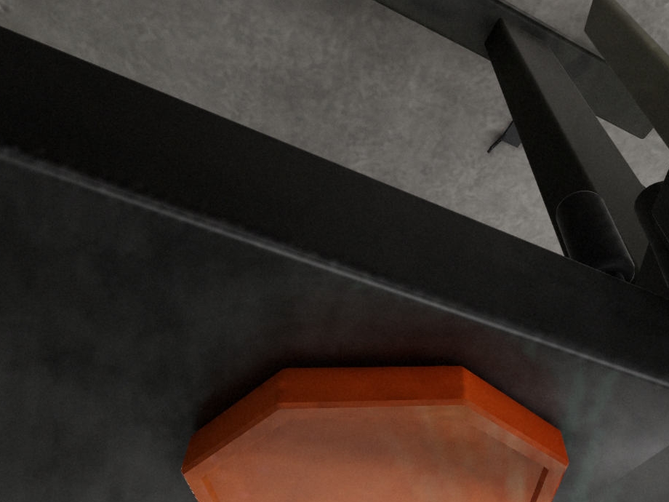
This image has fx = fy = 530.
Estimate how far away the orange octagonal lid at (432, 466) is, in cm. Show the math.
True size ≈ 6.3 cm
Endpoints: (180, 470), (568, 464)
Apparent size = √((568 - 180)² + (470 - 464)²) = 388 px
Depth = focal length × true size / apparent size = 530 × 6.3 / 388 = 8.6 cm
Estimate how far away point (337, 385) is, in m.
0.077
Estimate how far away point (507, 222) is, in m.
1.066
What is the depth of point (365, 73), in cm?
86.1
